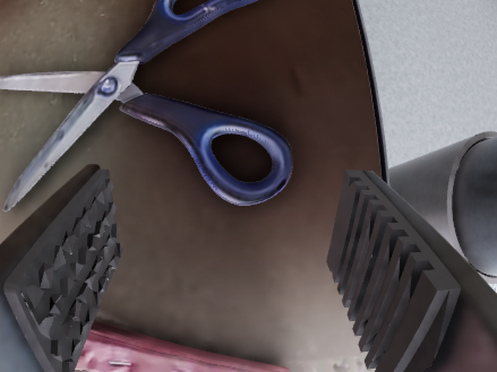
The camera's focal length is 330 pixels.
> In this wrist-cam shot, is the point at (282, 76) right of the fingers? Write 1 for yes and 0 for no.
1
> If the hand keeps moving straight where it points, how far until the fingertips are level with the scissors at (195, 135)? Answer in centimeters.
Counting only the direction the gripper points, the scissors at (195, 135) is ahead of the jaw tips by 10 centimeters.
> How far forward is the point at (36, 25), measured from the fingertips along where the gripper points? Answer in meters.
Along the tool axis, the point at (36, 25) sits beyond the tool tip by 0.15 meters.
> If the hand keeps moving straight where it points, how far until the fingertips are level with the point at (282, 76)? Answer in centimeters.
The point at (282, 76) lies ahead of the gripper tips, along the gripper axis, by 13 centimeters.
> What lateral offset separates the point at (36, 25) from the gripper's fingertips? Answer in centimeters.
The sideways correction needed to align the end effector with the point at (36, 25) is 13 centimeters left.
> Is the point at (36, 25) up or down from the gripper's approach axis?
In the tool frame, the vertical direction toward the point at (36, 25) is up.
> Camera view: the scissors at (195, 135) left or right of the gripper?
Aligning the TCP with the scissors at (195, 135) requires a shift to the left.
